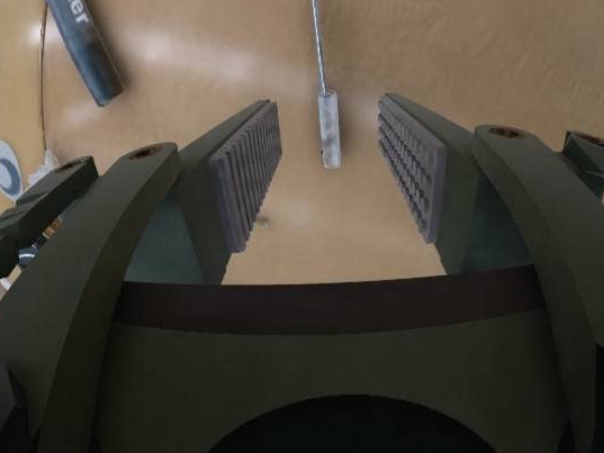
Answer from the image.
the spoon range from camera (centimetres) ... 14.3
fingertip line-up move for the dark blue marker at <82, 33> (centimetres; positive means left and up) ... +12.6, +5.6
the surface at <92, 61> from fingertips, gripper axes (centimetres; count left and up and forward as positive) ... +12.1, +3.9, +2.0
